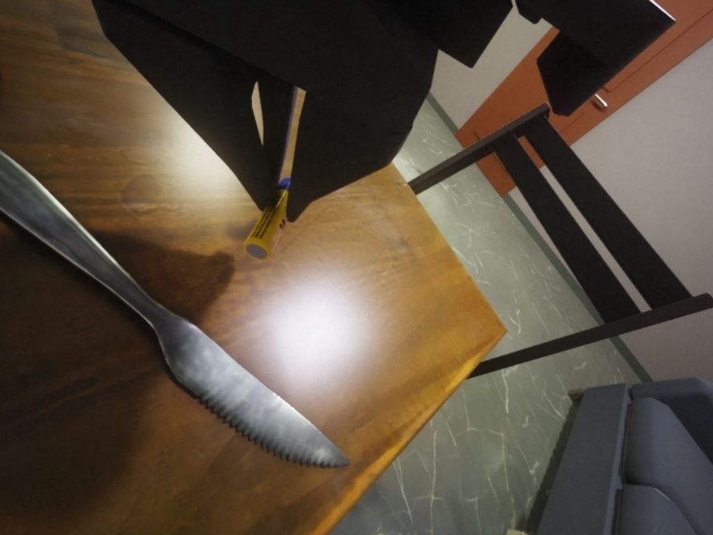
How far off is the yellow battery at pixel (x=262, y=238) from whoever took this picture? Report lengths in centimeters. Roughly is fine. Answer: About 10 cm.
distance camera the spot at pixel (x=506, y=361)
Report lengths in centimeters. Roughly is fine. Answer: About 45 cm.
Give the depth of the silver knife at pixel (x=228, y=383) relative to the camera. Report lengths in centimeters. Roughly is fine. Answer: About 11 cm.
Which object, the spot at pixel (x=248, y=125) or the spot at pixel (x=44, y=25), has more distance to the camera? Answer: The spot at pixel (x=44, y=25).
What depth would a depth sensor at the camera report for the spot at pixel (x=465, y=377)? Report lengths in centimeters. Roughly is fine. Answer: About 19 cm.
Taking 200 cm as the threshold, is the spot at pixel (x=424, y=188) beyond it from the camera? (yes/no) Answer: No.
